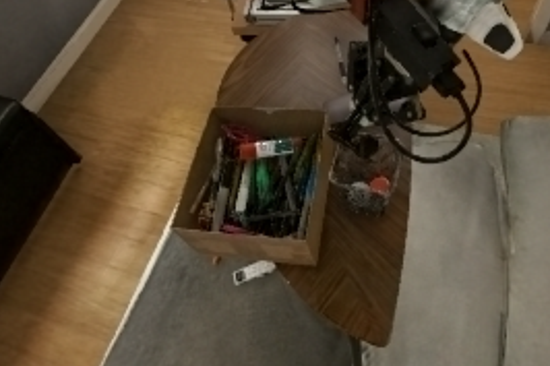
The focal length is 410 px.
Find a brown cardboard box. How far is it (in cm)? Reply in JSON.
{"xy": [257, 249], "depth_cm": 61.9}
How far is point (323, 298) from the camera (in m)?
0.636
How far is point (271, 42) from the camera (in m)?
0.905
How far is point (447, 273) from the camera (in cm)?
96.9
